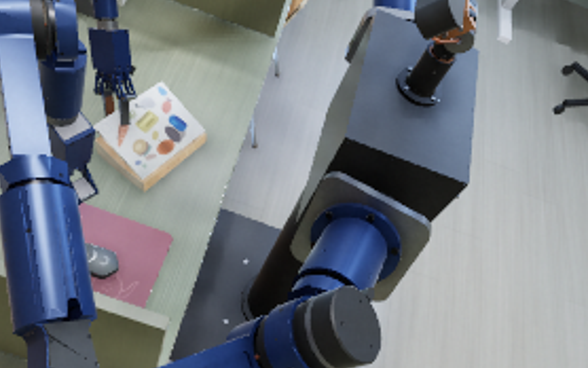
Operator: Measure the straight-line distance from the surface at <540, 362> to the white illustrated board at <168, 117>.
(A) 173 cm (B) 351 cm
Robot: (A) 173 cm
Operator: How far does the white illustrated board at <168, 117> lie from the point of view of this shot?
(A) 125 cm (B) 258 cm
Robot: (A) 125 cm
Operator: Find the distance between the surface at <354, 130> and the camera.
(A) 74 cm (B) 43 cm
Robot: (A) 74 cm
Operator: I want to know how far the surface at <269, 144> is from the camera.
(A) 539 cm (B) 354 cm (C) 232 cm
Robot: (C) 232 cm
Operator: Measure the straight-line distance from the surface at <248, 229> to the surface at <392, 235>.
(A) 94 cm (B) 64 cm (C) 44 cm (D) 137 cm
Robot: (A) 94 cm
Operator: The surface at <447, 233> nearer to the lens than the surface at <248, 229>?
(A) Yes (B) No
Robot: (B) No
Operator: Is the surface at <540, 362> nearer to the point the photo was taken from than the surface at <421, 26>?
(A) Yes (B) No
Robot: (B) No
